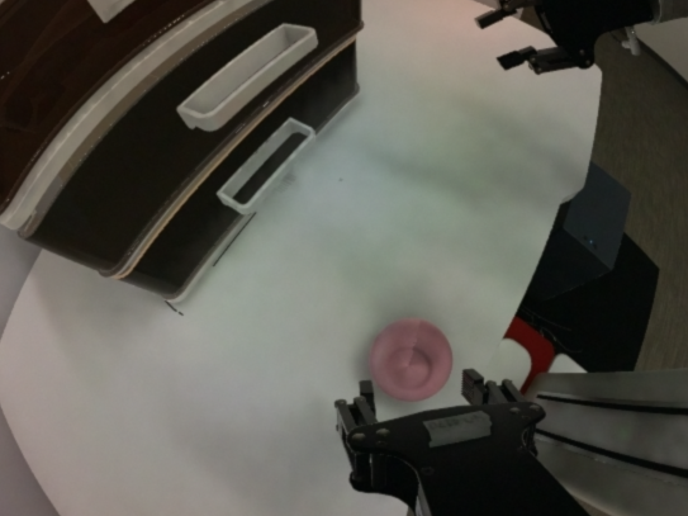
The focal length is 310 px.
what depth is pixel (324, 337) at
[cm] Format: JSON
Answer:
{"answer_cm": 26}
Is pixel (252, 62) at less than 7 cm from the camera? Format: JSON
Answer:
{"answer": false}
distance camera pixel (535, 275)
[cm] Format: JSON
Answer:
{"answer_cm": 87}
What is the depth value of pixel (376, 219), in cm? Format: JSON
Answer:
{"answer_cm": 30}
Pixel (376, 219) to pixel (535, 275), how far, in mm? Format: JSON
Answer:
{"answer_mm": 823}
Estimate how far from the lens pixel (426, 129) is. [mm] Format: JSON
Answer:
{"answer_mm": 335}
